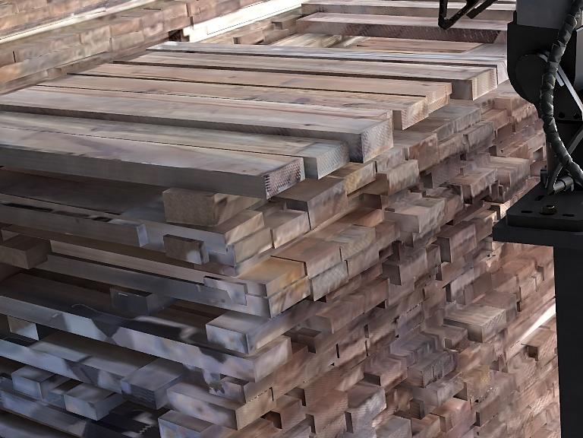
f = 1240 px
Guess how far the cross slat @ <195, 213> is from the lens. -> 111cm.
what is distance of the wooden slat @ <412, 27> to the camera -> 166cm.
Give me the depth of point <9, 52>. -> 153cm.
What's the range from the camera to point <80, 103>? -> 137cm.
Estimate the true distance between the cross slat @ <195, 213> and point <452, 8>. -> 78cm.
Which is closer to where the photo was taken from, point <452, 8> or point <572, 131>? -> Point <572, 131>.
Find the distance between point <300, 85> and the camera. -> 137cm.
